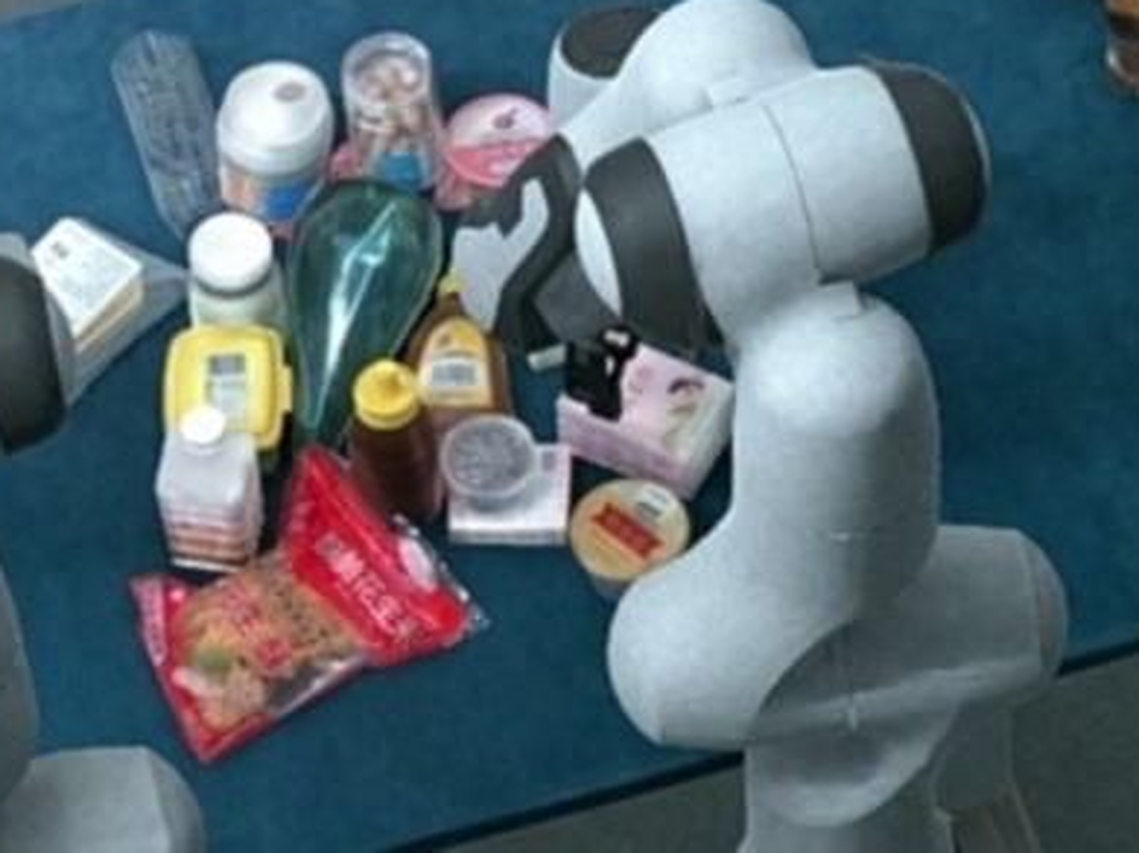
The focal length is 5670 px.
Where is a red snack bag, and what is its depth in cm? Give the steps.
Location: (398, 600)
Endpoints: (152, 655), (414, 528)
Apparent span = sqrt((414 - 152)^2 + (655 - 528)^2) = 291 px
Real span ≈ 18.5 cm
Distance = focal length * real span / apparent span = 5670 * 18.5 / 291 = 360.5 cm
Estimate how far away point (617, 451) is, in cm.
365.3
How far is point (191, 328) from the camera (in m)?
3.692
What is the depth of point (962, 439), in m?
3.676
